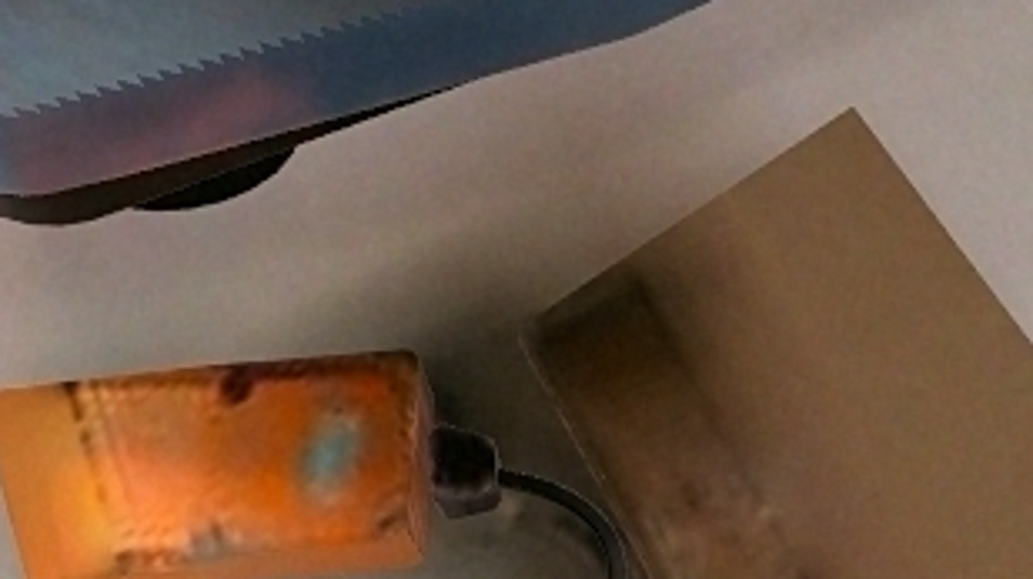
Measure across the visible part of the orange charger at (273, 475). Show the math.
Real span ≈ 21.8 cm
Edges: (7, 506), (497, 449)
Span in pixels = √((497 − 7)² + (506 − 449)²) = 493 px
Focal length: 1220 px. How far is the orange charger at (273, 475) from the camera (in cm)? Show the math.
Depth = focal length × real span ÷ span in pixels = 1220 × 21.8 ÷ 493 = 53.9 cm
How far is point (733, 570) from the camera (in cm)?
55.4
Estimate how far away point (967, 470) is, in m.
0.568
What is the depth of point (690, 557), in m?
0.557
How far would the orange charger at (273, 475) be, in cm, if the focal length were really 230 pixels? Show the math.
Depth = focal length × real span ÷ span in pixels = 230 × 21.8 ÷ 493 = 10.2 cm
